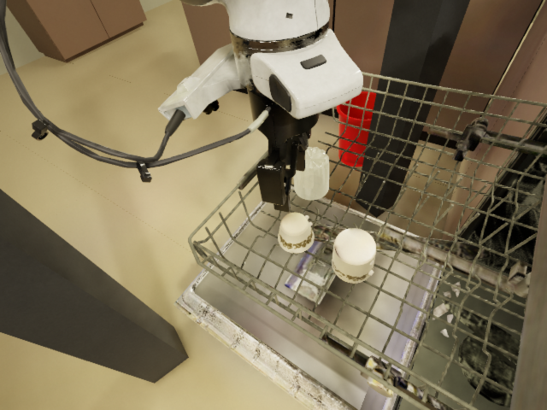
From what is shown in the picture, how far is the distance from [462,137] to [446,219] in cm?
65.8

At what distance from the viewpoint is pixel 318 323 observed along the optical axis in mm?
743

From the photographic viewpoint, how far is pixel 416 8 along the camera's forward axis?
2.044 feet

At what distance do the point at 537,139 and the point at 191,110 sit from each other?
61.5 centimetres

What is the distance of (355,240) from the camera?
429mm

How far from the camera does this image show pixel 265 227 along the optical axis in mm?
945

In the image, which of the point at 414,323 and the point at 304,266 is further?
the point at 304,266

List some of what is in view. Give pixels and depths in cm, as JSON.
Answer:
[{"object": "brown panel", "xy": [535, 38], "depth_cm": 82.0}, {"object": "small floral cup", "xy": [348, 264], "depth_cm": 41.6}]

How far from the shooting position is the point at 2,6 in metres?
0.187

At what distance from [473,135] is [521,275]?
27.6 cm

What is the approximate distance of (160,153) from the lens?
0.235m

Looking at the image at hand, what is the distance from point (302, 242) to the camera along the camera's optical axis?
0.488 m

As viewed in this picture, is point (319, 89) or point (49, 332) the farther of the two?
point (49, 332)

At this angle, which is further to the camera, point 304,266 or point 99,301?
point 304,266

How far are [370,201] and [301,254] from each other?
42.8cm

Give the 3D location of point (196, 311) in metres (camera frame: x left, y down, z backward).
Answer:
(0.222, 0.306, -0.823)

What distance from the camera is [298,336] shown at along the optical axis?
2.385ft

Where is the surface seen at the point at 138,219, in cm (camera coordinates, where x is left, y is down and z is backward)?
(59.6, 6.2, -126.7)
